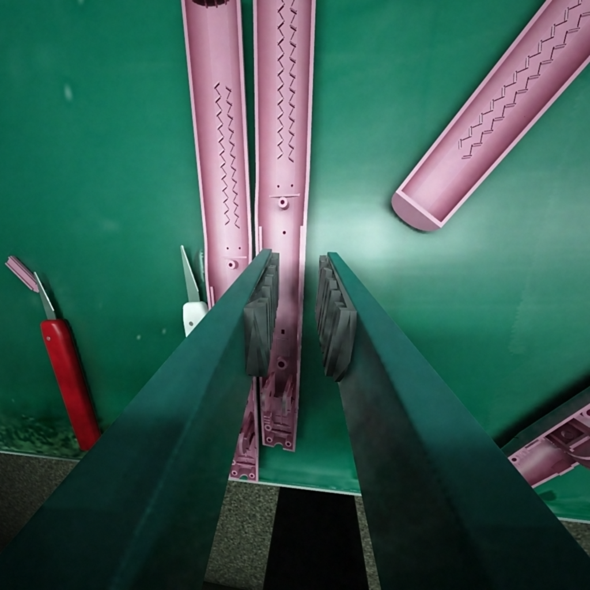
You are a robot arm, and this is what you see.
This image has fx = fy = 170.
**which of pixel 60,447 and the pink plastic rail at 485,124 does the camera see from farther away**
pixel 60,447

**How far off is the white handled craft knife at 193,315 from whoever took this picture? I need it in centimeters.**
11 centimeters

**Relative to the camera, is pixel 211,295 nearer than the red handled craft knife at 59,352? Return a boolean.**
true

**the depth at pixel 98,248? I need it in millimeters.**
123 millimeters

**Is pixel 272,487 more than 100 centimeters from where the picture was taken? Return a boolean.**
true

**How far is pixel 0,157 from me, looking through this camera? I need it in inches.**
5 inches

